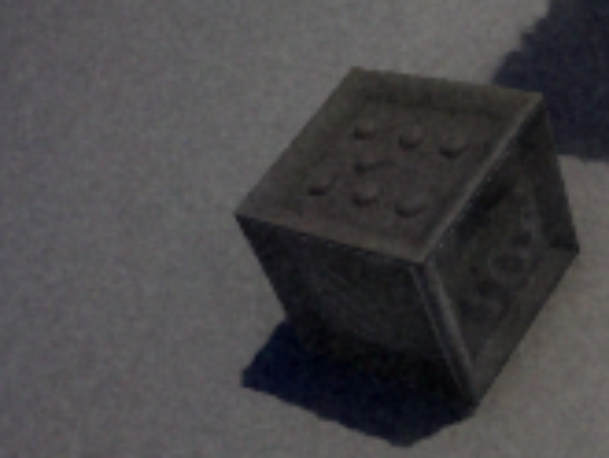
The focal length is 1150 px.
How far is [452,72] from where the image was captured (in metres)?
0.379

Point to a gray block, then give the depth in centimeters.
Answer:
[411, 201], 26.4 centimeters

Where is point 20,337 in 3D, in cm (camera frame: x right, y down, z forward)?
(-9.0, 3.4, 35.7)

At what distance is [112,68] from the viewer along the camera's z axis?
0.451 m

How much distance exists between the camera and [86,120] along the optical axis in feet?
1.417

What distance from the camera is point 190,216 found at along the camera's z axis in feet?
1.220

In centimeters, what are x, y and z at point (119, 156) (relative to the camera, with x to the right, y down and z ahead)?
(-6.6, -2.6, 40.8)

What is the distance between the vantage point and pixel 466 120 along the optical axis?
0.282m

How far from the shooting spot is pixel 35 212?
0.402 m

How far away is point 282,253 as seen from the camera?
288mm

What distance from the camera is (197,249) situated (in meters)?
0.359
